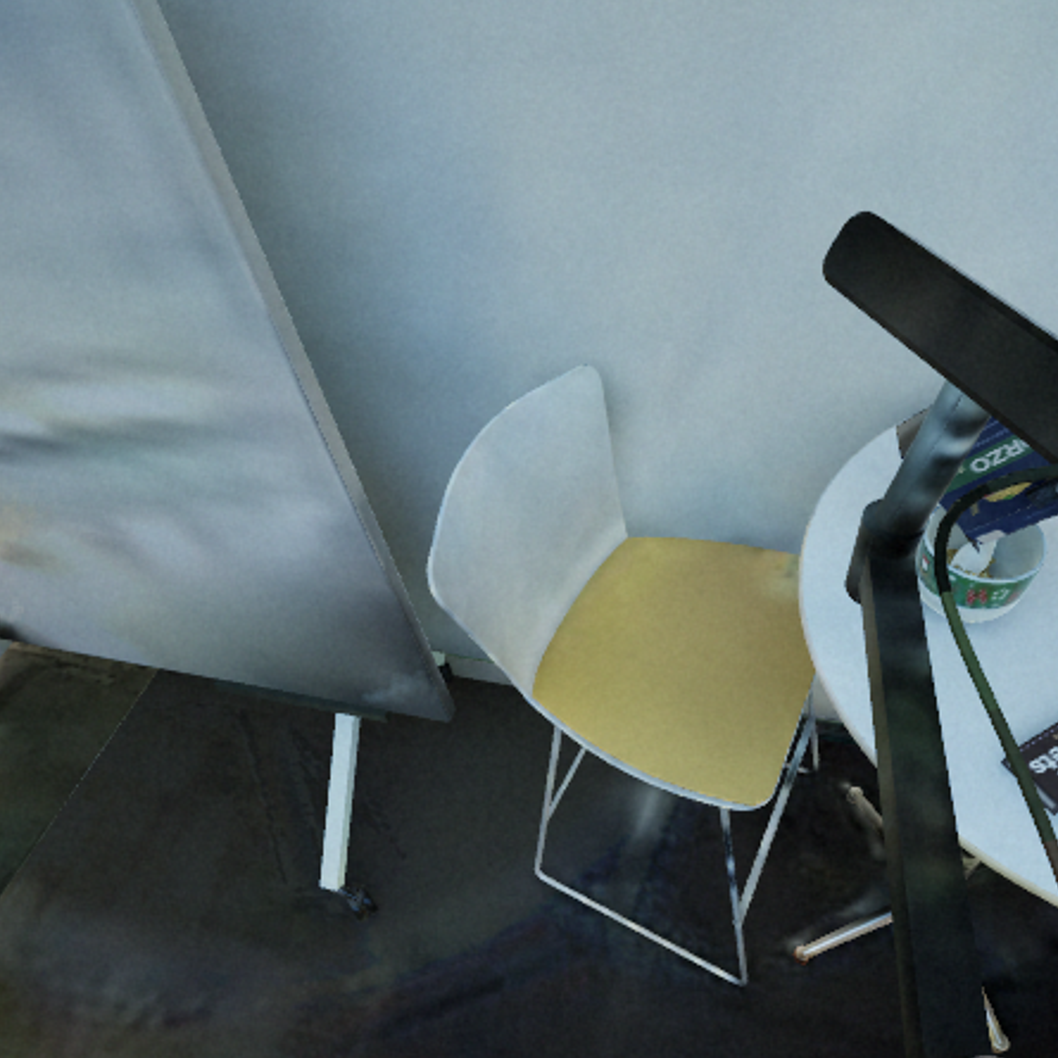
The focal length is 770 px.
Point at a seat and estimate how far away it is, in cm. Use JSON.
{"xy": [626, 626], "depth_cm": 125.5}
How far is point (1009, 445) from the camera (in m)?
0.670
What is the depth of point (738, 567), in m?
1.286
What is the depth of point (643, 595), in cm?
128.6
